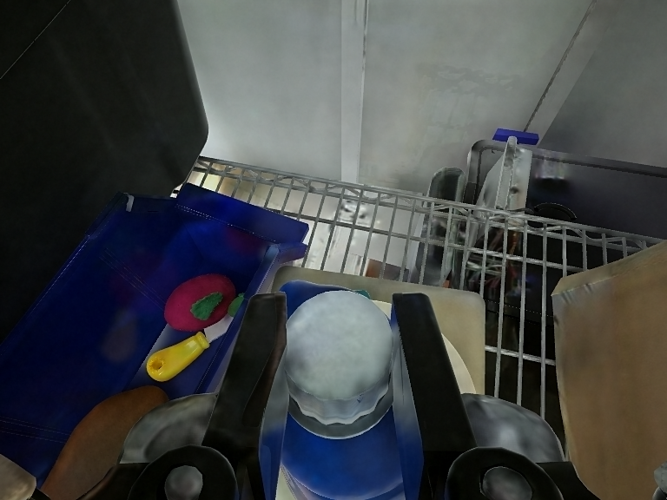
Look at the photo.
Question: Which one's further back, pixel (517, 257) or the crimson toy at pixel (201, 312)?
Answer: pixel (517, 257)

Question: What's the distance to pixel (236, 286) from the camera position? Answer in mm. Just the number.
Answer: 423

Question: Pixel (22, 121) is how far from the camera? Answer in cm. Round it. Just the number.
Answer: 26

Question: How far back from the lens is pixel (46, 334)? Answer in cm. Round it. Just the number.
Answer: 29

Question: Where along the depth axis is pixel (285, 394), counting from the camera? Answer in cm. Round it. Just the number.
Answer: 8

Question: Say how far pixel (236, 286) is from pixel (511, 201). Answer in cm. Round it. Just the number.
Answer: 44

